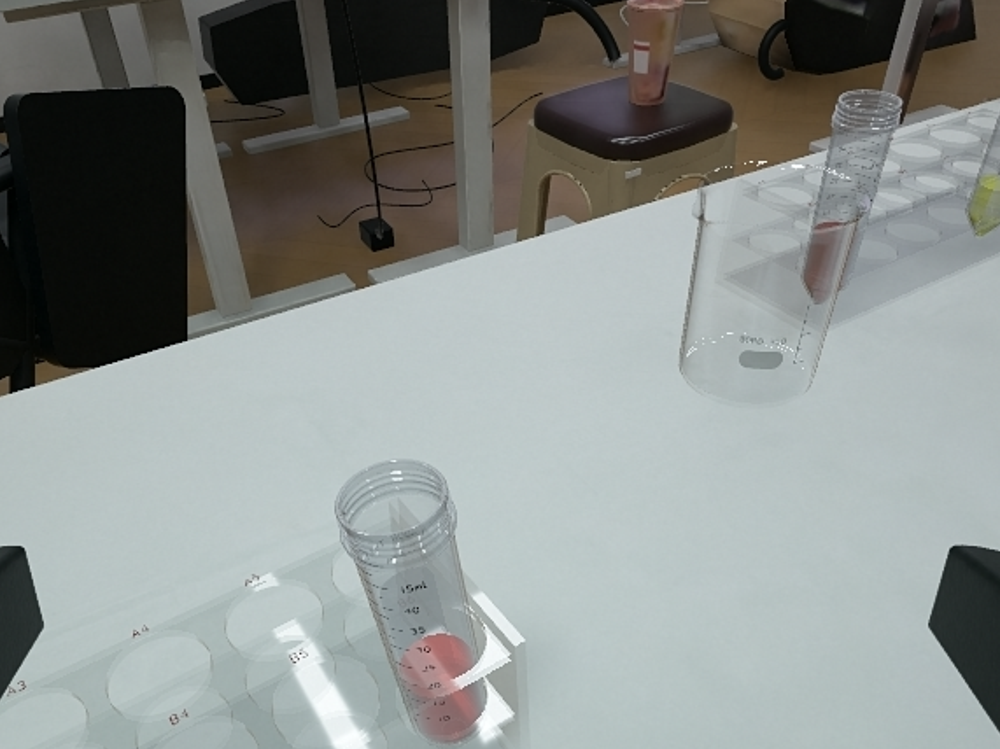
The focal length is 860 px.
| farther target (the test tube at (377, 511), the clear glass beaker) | the clear glass beaker |
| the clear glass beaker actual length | 0.122 m |
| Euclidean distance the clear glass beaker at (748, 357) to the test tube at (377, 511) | 0.250 m |
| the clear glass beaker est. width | 0.069 m |
